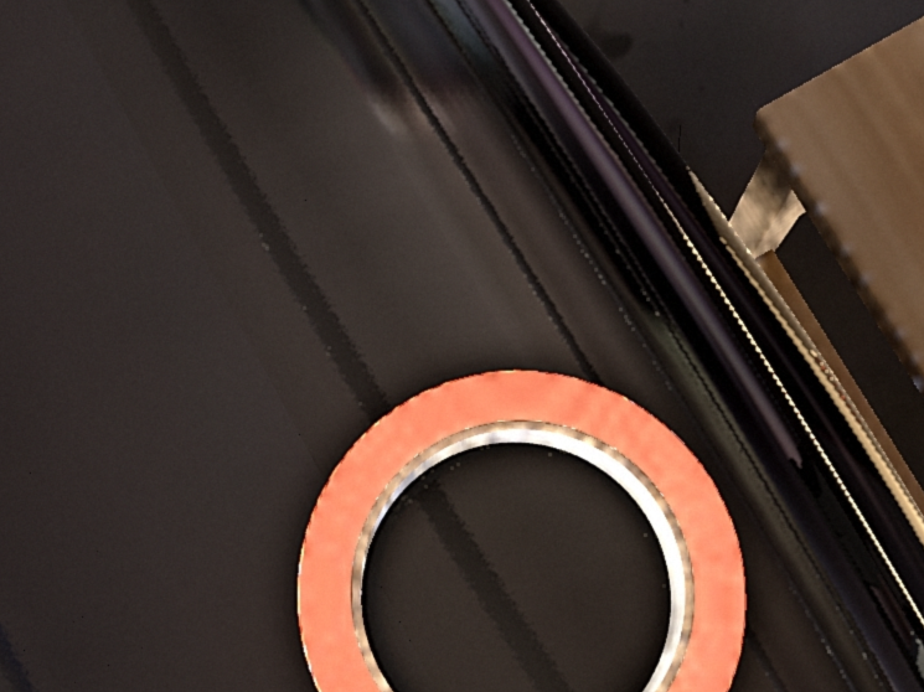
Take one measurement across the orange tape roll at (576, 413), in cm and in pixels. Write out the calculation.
True span ≈ 10.0 cm
Edges: (300, 557), (742, 637)
Apparent span = sqrt((742 - 300)^2 + (637 - 557)^2) = 449 px
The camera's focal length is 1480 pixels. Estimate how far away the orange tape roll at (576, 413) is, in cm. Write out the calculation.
Distance from the camera = focal length * true span / apparent span = 1480 * 10.0 / 449 = 33.0 cm
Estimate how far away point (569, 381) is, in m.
0.340
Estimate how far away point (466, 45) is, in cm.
37.9
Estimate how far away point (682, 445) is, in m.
0.338
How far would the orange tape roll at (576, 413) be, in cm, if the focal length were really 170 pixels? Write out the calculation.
Distance from the camera = focal length * true span / apparent span = 170 * 10.0 / 449 = 3.8 cm
